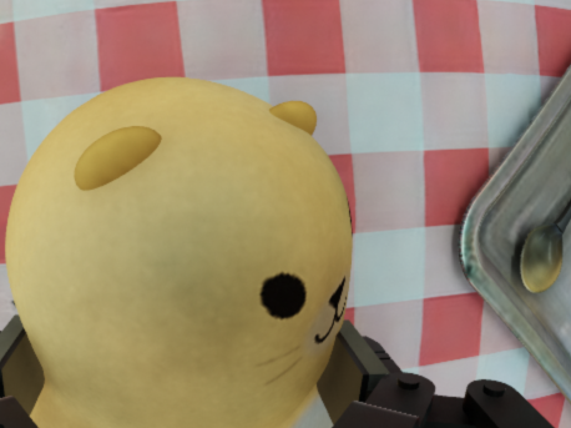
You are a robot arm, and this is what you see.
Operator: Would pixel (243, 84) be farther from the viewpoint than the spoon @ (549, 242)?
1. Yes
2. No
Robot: 2.
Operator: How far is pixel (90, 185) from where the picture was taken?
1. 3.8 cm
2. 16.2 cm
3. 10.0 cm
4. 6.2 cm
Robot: 3.
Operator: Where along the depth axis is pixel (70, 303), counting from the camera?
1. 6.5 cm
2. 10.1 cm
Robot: 2.
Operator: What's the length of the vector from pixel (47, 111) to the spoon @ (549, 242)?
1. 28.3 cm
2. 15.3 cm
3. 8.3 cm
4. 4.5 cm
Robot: 1.
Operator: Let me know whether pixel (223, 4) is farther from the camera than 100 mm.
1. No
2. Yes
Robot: 2.
